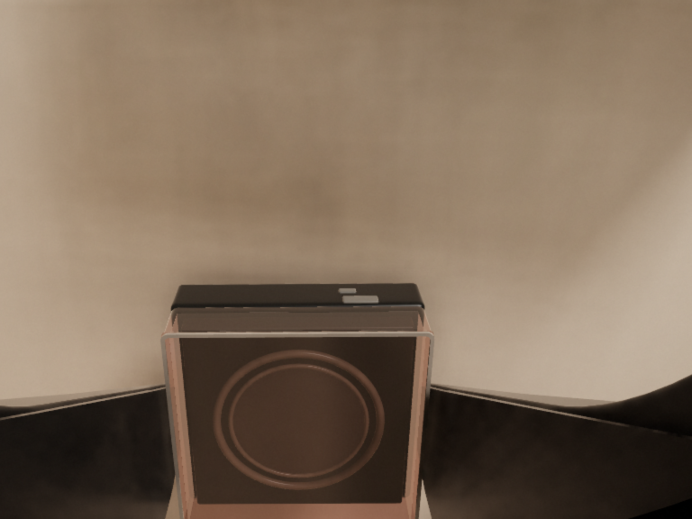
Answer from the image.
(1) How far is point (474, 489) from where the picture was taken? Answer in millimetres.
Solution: 89 mm.
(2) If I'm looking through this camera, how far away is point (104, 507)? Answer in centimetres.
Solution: 8.0 cm.
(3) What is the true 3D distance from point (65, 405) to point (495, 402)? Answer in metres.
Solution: 0.048 m.
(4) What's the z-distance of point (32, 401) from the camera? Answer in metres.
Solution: 0.069 m.
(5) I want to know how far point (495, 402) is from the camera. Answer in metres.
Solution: 0.080 m.
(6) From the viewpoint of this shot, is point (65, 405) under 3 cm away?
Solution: No.
